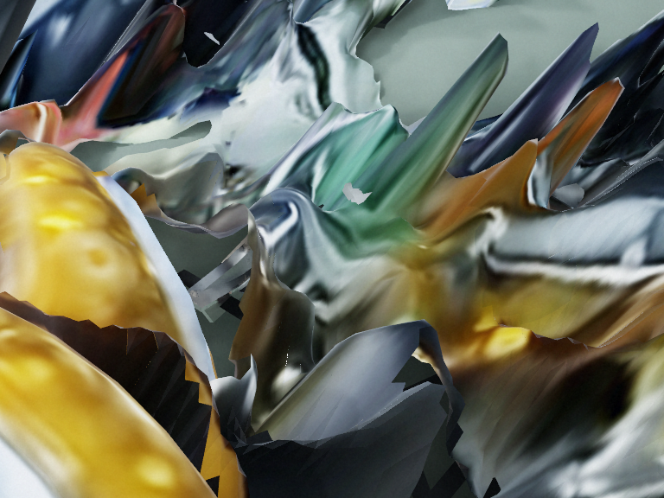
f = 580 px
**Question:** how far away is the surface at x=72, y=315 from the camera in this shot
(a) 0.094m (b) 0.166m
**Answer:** (a) 0.094m

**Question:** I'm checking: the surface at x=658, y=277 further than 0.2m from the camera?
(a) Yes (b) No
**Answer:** (b) No

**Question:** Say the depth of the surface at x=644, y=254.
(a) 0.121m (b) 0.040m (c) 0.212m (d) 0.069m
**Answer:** (a) 0.121m

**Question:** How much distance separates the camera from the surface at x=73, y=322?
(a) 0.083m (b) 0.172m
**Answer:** (a) 0.083m

